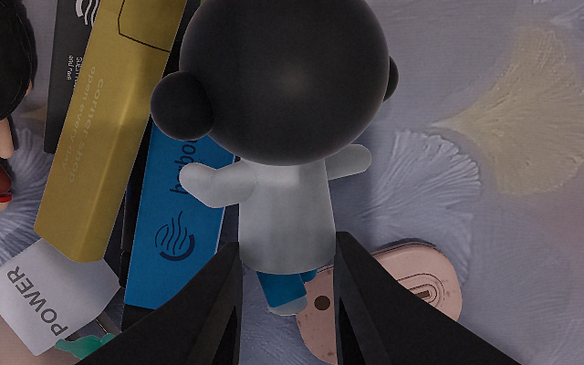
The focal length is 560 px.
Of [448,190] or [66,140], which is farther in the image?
[448,190]

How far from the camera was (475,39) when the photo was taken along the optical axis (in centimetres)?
17.5

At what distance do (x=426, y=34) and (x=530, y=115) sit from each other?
0.043m

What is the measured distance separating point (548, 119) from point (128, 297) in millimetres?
143

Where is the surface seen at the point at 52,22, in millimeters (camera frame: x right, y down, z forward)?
(-74, -50, 173)

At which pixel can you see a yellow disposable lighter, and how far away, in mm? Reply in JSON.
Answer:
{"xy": [134, 36], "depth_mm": 142}

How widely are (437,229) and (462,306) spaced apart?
0.030 meters

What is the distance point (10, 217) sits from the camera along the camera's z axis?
186mm

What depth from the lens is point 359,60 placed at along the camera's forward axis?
9.7cm

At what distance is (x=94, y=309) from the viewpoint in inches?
6.45

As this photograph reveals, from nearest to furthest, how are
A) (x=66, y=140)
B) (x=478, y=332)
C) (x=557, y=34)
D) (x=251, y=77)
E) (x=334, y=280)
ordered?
(x=251, y=77)
(x=334, y=280)
(x=66, y=140)
(x=557, y=34)
(x=478, y=332)

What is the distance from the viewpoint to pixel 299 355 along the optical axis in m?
0.196

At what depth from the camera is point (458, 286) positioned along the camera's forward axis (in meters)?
0.185

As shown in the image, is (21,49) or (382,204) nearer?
(21,49)

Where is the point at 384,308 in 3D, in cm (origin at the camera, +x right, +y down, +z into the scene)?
(1.3, 1.8, 8.0)

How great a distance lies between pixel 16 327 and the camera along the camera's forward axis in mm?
163

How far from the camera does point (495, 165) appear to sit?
0.183m
